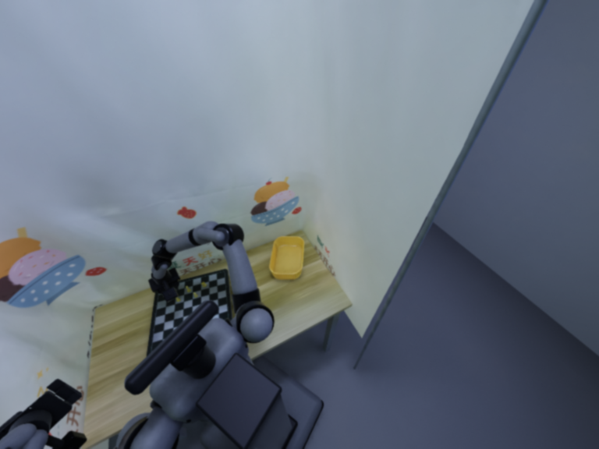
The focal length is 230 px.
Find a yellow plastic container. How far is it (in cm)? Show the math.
Pixel: (288, 251)
Opposite edges: (270, 256), (303, 259)
Span in the image = √((303 − 270)² + (259 − 256)²) = 33 px
Real span ≈ 17.9 cm
Distance from the camera = focal length × real span ÷ span in the image = 230 × 17.9 ÷ 33 = 124.8 cm
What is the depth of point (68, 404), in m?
0.510
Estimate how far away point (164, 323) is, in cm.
99.8
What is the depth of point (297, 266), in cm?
125.2
